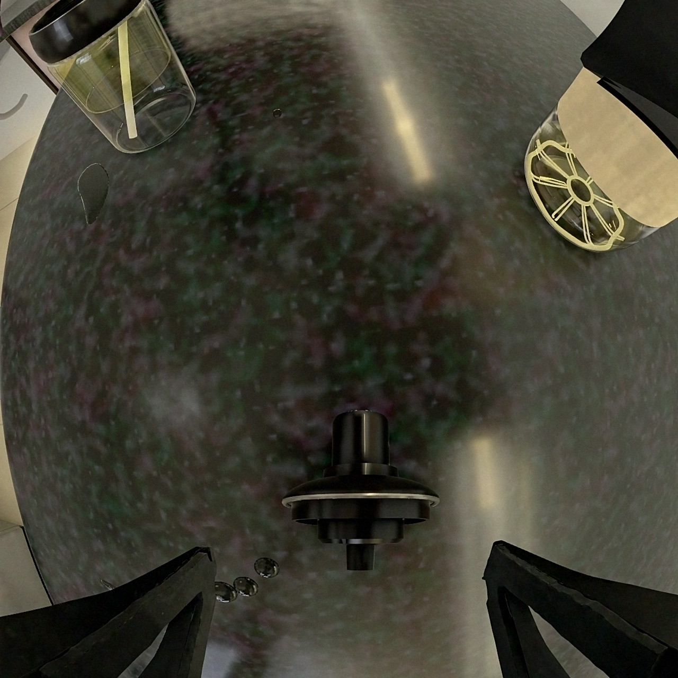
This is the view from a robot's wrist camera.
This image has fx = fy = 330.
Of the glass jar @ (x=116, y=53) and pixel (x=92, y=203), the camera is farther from pixel (x=92, y=203).
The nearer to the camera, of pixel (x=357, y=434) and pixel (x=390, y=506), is pixel (x=390, y=506).
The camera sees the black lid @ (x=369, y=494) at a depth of 86 mm.
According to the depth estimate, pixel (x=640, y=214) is 92 mm from the camera.
